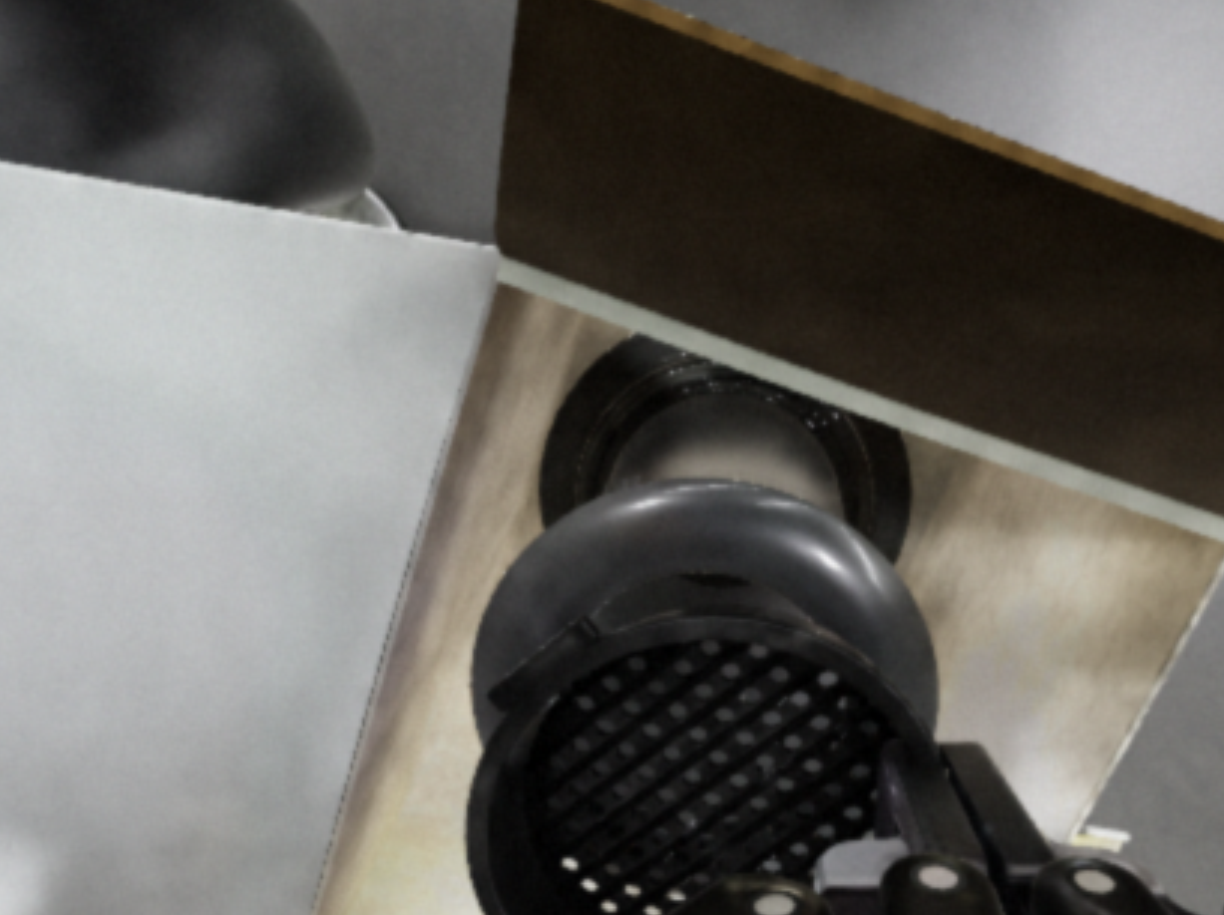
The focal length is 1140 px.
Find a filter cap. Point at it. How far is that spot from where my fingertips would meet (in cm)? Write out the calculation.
Where the fingertips would meet: at (925, 801), depth ~ 16.8 cm
Filter cap: at (507, 856), depth ~ 17.4 cm
Ahead = object depth - fingertip depth = 17.4 - 16.8 = 0.6 cm
Right of the fingertips ~ -6.2 cm
Down from the fingertips ~ 0.9 cm
Distance = sqrt(ahead**2 + right**2 + down**2) = sqrt(0.6**2 + (-6.2)**2 + 0.9**2) = 6.3 cm
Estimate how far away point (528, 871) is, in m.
0.18
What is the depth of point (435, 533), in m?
0.18
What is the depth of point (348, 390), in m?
0.15
